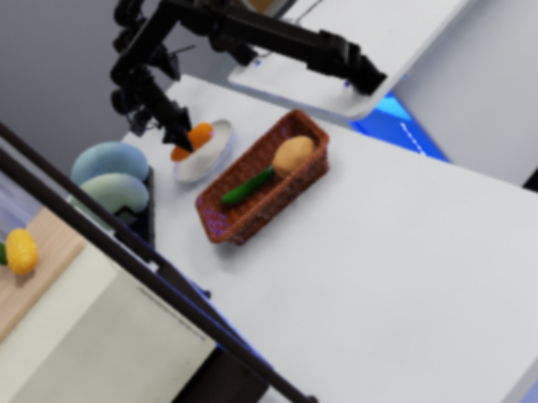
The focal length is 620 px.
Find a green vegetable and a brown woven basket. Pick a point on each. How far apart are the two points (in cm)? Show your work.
Green vegetable: at (261, 179), depth ≈ 122.3 cm
Brown woven basket: at (220, 228), depth ≈ 119.9 cm
Difference across the image ≈ 12.5 cm
Depth difference = 122.3 - 119.9 = 2.4 cm
Straight-line distance = √(difference across the image² + depth difference²) = √(12.5² + 2.4²) = 12.7 cm
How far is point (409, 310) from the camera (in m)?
0.80
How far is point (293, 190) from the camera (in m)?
1.13
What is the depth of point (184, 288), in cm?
99.1
